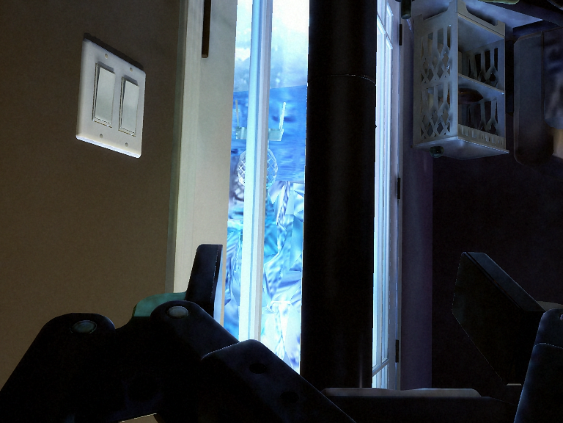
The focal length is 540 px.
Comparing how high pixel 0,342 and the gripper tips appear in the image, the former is lower.
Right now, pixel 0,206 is 433 mm from the gripper tips.
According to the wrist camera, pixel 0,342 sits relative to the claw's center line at 211 mm down.
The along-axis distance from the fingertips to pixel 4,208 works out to 336 mm.
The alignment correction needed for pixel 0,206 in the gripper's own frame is 260 mm left and 93 mm down.
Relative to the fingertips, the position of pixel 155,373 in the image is lower.
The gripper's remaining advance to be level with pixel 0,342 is 289 mm.
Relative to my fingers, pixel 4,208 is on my left.
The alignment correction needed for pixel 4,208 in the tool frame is 258 mm left and 96 mm down.
